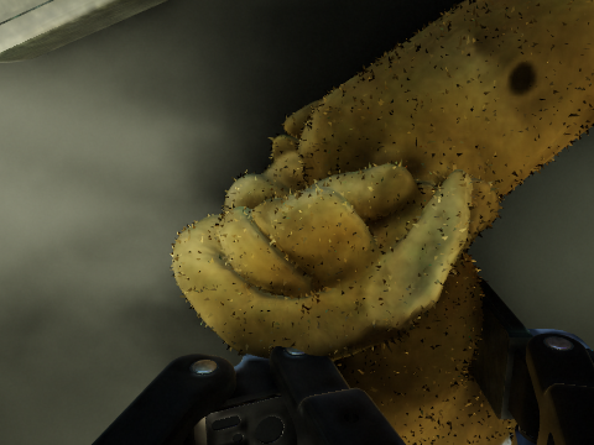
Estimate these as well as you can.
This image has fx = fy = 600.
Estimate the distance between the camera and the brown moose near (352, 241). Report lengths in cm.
11.8 cm
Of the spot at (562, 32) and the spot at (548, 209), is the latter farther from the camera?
yes
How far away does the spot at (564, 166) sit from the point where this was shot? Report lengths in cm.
18.2 cm
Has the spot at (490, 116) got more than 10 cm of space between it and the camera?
yes
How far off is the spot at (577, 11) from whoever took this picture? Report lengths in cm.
11.8 cm
